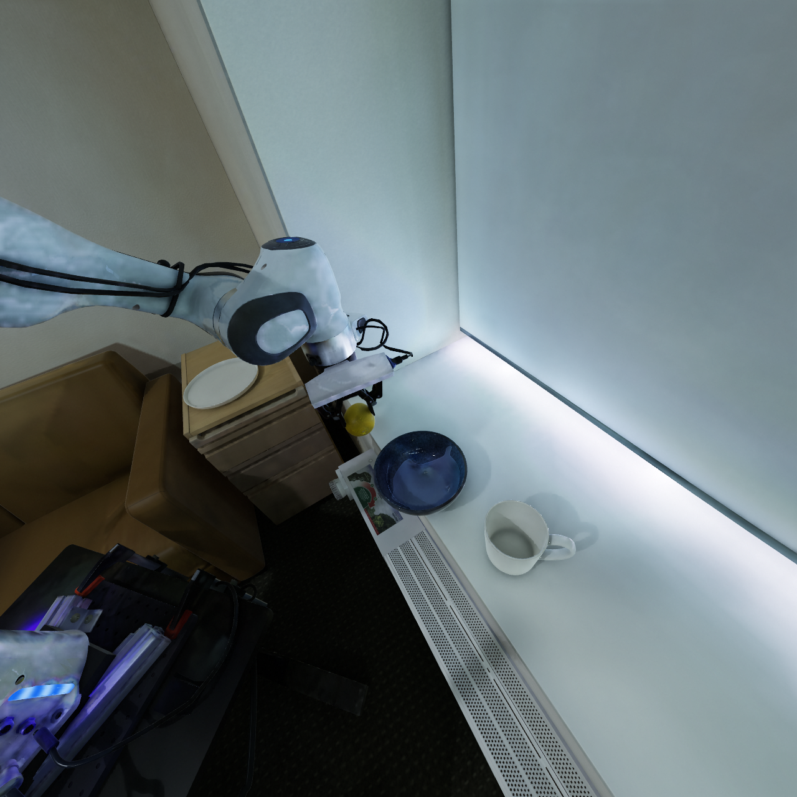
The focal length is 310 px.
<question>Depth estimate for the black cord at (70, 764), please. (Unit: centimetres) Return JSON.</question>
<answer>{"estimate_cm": 40}</answer>
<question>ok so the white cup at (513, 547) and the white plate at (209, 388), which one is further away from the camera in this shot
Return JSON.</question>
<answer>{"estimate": "white plate"}</answer>
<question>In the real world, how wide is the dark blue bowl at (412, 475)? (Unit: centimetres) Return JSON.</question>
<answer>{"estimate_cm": 19}</answer>
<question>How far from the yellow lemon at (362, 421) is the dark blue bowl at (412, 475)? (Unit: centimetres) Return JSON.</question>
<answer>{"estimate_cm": 16}</answer>
